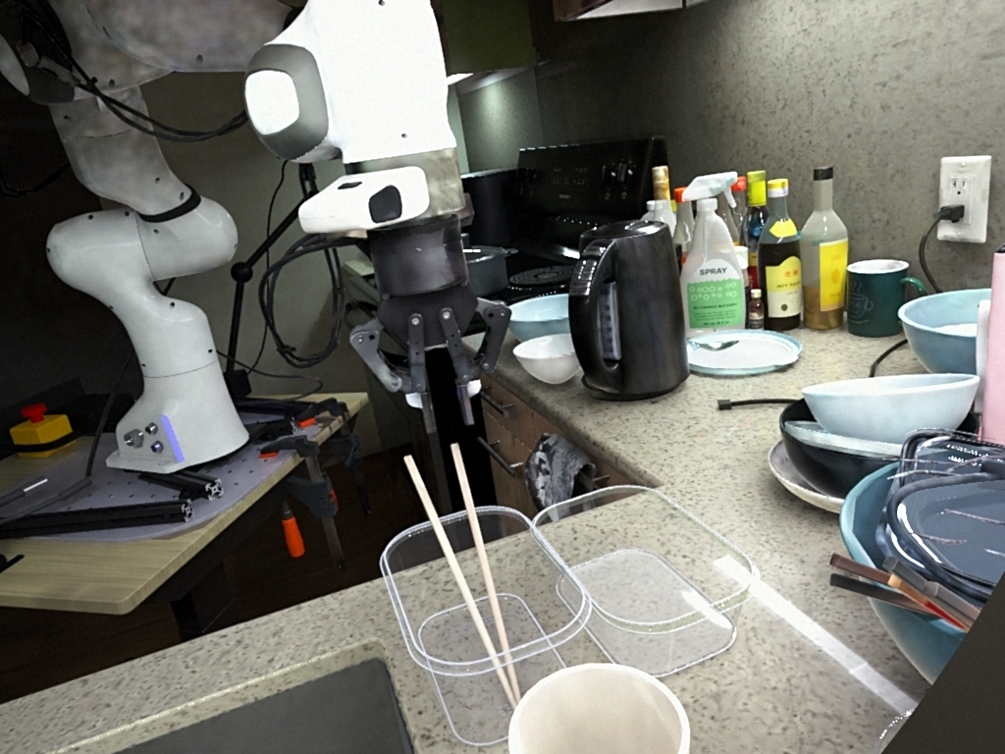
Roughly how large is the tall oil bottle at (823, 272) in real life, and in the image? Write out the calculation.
True size: about 24.4 cm
Edge pixels: (823, 179), (823, 330)
Apparent size = 330 - 179 = 151 px
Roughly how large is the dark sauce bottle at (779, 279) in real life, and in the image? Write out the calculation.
True size: about 22.4 cm
Edge pixels: (775, 197), (782, 331)
Apparent size = sqrt((782 - 775)^2 + (331 - 197)^2) = 134 px
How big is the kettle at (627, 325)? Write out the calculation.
True size: about 24.0 cm
Edge pixels: (615, 222), (635, 394)
Apparent size = sqrt((635 - 615)^2 + (394 - 222)^2) = 173 px
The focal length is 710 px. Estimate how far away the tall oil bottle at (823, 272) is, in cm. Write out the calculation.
Distance from the camera = focal length * true size / apparent size = 710 * 24.4 / 151 = 114.7 cm
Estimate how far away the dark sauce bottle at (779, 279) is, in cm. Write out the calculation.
Distance from the camera = focal length * true size / apparent size = 710 * 22.4 / 134 = 118.7 cm
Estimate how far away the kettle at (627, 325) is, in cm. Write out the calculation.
Distance from the camera = focal length * true size / apparent size = 710 * 24.0 / 173 = 98.5 cm
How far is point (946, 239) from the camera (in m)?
1.04
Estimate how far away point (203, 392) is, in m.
1.09
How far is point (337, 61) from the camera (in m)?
0.49
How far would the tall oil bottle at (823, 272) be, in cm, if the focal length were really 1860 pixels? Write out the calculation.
Distance from the camera = focal length * true size / apparent size = 1860 * 24.4 / 151 = 300.6 cm
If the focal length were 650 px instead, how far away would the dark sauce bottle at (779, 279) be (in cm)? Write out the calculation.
Distance from the camera = focal length * true size / apparent size = 650 * 22.4 / 134 = 108.7 cm
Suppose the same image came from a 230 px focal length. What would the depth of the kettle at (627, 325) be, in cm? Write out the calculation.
Distance from the camera = focal length * true size / apparent size = 230 * 24.0 / 173 = 31.9 cm
